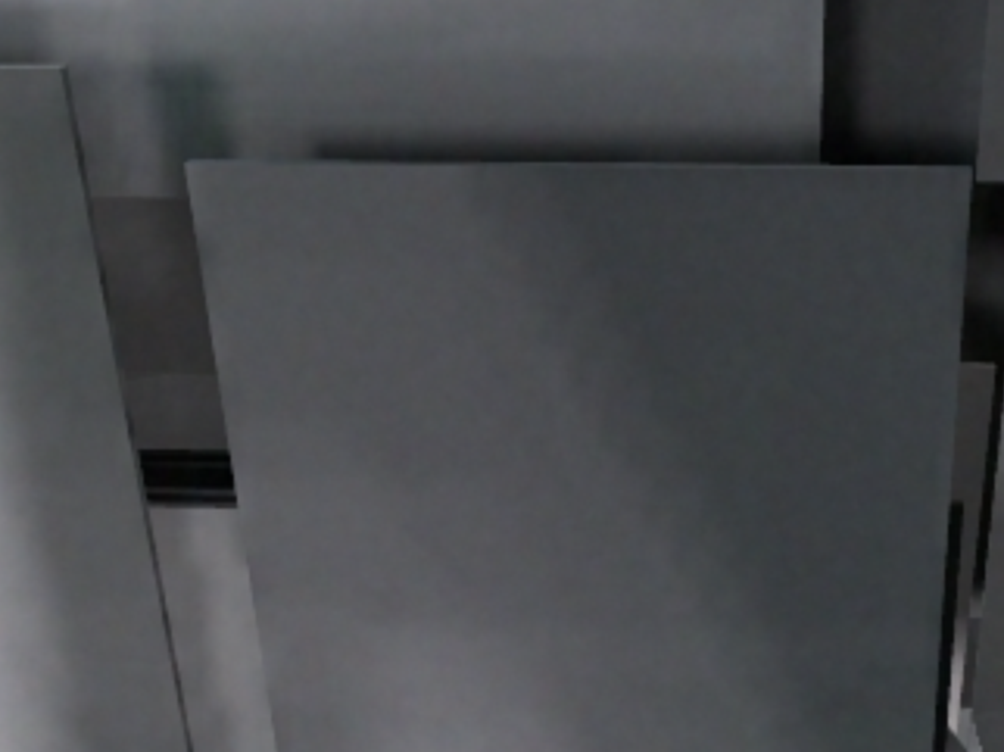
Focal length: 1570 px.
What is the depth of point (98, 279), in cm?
7.4
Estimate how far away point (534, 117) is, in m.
0.077
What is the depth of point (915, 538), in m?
0.079
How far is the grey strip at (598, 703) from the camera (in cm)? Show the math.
Real size ≈ 3.6 cm
Edge pixels: (268, 701), (935, 707)
Size in pixels = sqrt((935 - 268)^2 + (707 - 701)^2) = 667 px
Depth = focal length * real size / size in pixels = 1570 * 3.6 / 667 = 8.5 cm
